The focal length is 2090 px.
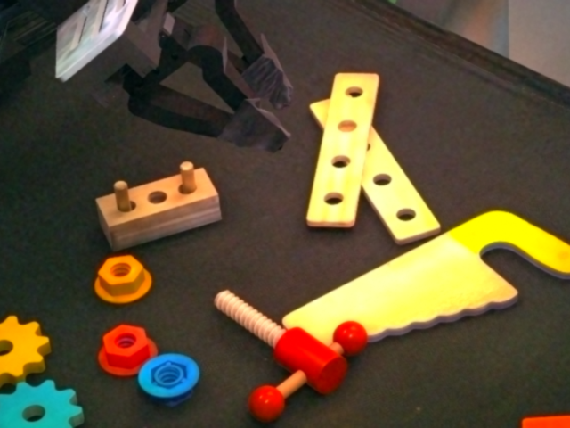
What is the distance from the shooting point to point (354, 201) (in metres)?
1.284

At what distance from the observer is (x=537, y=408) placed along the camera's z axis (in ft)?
3.778

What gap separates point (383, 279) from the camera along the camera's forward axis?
1.233m

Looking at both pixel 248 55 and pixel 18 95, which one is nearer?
pixel 248 55

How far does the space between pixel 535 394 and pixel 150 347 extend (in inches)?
8.80

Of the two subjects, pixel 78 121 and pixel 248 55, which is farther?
pixel 78 121

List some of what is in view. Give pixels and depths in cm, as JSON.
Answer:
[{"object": "wooden strip", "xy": [350, 183], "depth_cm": 129.8}, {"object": "clamp", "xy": [310, 364], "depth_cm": 116.2}, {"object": "nut", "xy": [114, 284], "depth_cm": 124.0}, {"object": "toy saw", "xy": [396, 293], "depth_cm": 122.3}, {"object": "wooden block", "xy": [118, 218], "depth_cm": 127.3}]

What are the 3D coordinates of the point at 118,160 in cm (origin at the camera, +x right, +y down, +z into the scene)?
(-10.8, -3.4, 135.1)

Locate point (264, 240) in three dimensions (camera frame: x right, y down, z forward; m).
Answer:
(-0.012, 0.016, 1.279)

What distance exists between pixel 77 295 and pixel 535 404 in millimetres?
287

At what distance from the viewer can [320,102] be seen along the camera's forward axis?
1.371m

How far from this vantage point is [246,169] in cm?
133.3

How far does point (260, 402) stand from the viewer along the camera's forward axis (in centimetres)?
114.8

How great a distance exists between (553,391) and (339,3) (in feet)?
1.341

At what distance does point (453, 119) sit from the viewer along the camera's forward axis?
135.6cm

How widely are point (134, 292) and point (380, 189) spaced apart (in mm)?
170

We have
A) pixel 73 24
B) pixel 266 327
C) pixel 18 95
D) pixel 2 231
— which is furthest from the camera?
pixel 18 95

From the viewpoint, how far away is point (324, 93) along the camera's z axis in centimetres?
138.9
